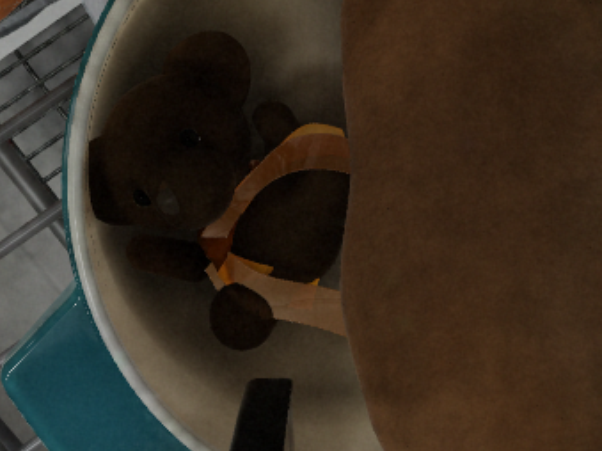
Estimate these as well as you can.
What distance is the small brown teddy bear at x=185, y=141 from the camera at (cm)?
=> 20.5 cm.
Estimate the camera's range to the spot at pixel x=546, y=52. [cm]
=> It's about 18.9 cm away.
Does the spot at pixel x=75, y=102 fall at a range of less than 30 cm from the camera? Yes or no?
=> yes
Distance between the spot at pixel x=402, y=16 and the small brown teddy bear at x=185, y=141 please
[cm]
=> About 4.9 cm.
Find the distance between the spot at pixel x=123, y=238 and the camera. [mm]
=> 230 mm, roughly.
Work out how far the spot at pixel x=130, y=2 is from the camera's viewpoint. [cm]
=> 17.0 cm from the camera.
